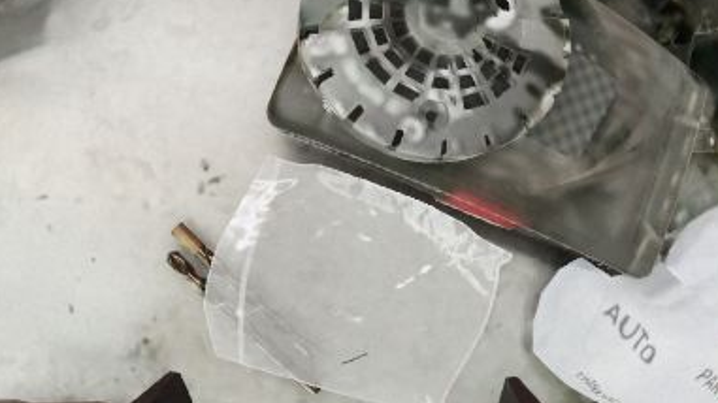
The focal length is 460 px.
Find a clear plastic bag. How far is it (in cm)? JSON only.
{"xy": [338, 257], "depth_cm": 23.9}
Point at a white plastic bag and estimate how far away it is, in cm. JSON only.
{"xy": [698, 373], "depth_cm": 20.8}
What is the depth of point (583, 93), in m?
0.19
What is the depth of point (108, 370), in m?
0.23
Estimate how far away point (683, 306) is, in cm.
21.5
